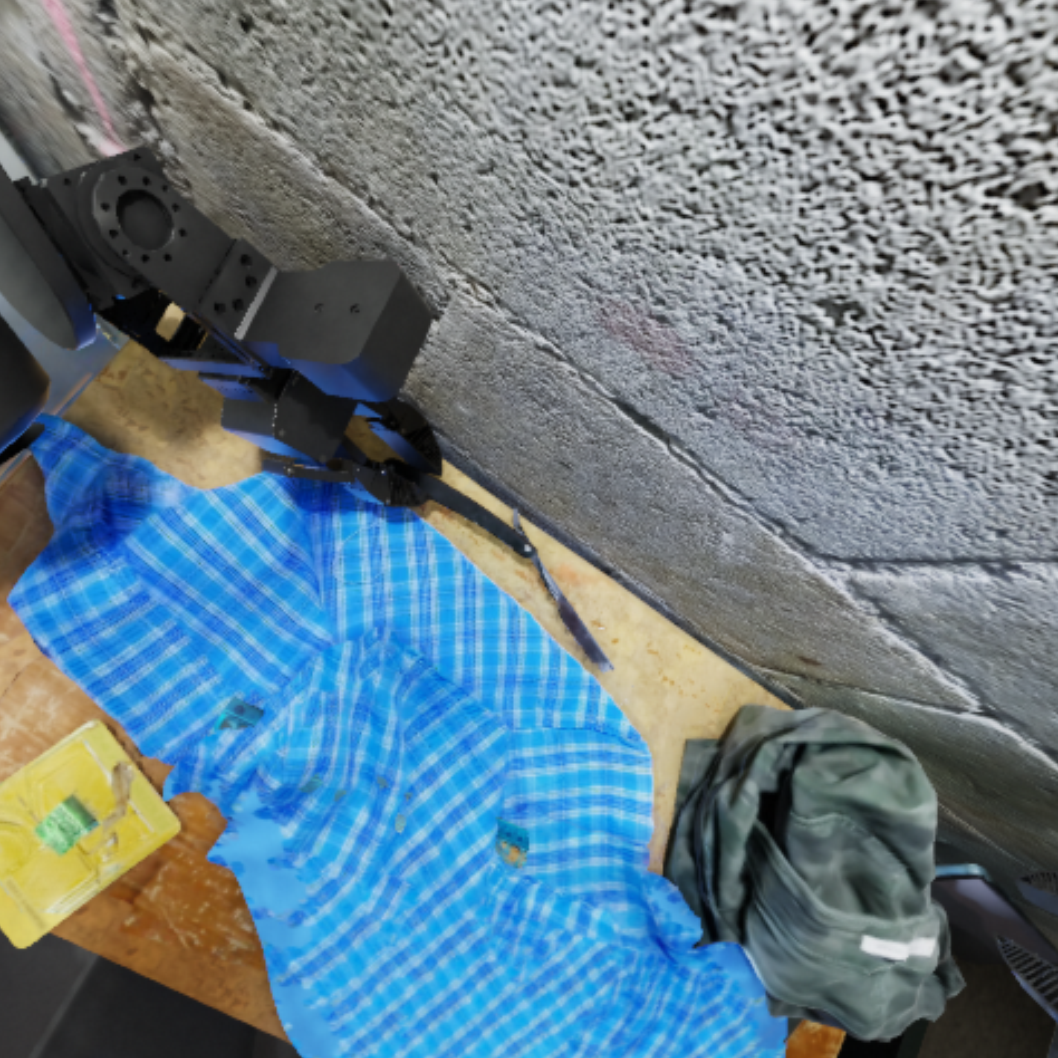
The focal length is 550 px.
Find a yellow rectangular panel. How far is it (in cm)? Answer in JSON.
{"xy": [36, 820], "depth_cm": 37.5}
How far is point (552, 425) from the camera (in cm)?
33.6
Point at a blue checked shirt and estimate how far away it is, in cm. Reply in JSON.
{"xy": [382, 626], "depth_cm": 43.2}
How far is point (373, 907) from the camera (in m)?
0.405
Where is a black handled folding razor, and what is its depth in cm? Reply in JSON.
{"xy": [467, 505], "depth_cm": 43.4}
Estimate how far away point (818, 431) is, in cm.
21.6
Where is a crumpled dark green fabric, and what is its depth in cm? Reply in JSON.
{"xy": [820, 922], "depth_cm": 38.1}
